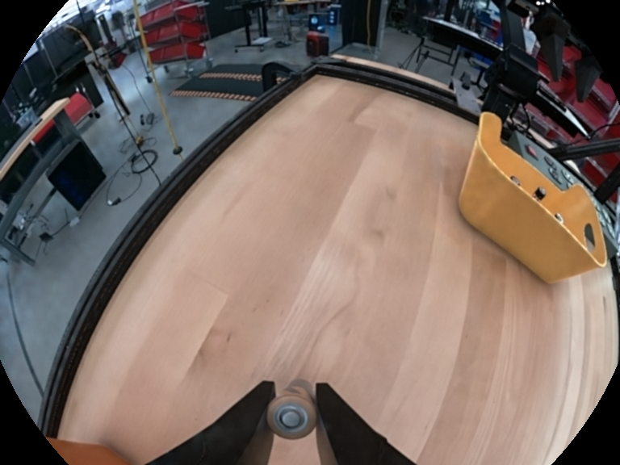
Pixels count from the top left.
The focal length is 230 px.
Which has the lower depth value, the spot at pixel column 445, row 186 or the yellow bin at column 508, row 207? Answer in a sentence.
Answer: Of the two, the spot at pixel column 445, row 186 and the yellow bin at column 508, row 207, the one nearest the camera is the yellow bin at column 508, row 207.
what is distance of the spot at pixel column 428, row 173 to the camera
(in cm) Answer in a sentence.
Answer: Relative to the camera, the spot at pixel column 428, row 173 sits at a depth of 24.1 centimetres.
Is the spot at pixel column 465, row 441 or is the spot at pixel column 92, row 284 the farther one from the camera? Answer in a sentence.
Answer: Of the spot at pixel column 465, row 441 and the spot at pixel column 92, row 284, the more distant from the viewpoint is the spot at pixel column 92, row 284.
Give me the depth of the spot at pixel column 83, row 263. (in cm) Answer in a sentence.
Answer: As far as I can tell, the spot at pixel column 83, row 263 is 104.0 centimetres from the camera.
